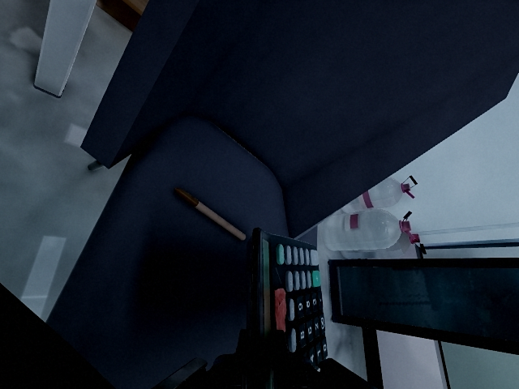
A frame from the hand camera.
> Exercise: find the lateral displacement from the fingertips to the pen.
7.1 cm to the left
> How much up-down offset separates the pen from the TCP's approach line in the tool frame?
10.1 cm up
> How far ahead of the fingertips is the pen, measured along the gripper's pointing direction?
about 11.7 cm
